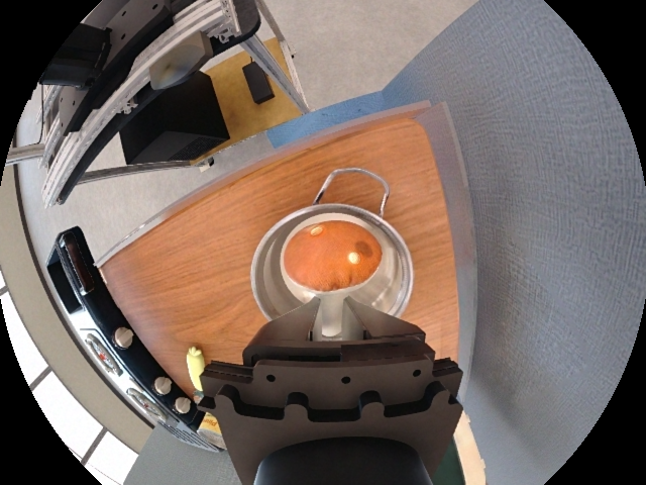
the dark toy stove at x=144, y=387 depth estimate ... 20 centimeters
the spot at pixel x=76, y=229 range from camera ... 17 centimeters
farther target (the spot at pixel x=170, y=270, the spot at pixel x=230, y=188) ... The spot at pixel x=170, y=270
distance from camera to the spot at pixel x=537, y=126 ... 9 centimeters
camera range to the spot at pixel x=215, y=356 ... 21 centimeters
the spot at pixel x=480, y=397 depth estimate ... 25 centimeters
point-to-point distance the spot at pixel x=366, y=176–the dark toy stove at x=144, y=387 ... 38 centimeters
